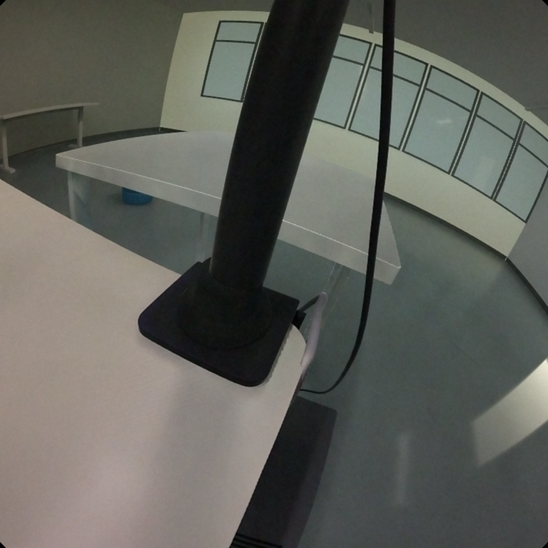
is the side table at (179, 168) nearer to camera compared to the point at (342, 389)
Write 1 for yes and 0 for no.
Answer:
1
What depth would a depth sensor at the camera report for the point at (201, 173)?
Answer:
about 14.4 inches
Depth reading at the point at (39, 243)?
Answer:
about 6.1 inches
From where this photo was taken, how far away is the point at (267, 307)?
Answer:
about 5.8 inches
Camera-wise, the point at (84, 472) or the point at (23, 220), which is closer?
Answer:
the point at (84, 472)
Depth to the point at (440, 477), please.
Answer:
about 26.7 inches
